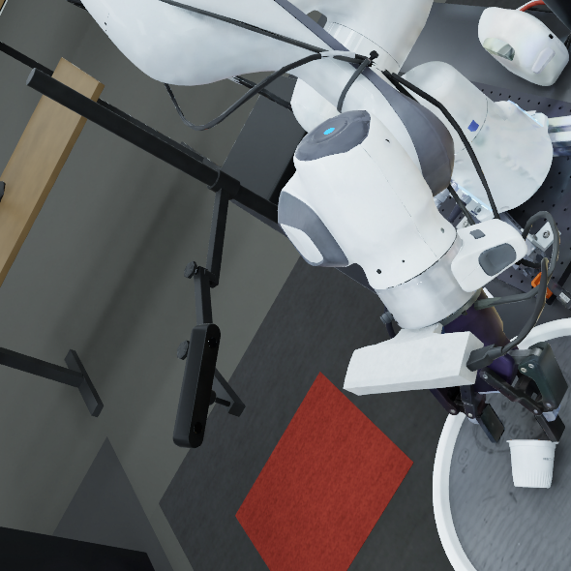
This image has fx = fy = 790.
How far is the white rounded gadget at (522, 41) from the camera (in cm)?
138.9
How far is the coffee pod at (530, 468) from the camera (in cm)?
75.6
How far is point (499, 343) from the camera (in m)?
0.701
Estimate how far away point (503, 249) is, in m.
0.663
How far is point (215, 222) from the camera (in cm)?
151.7
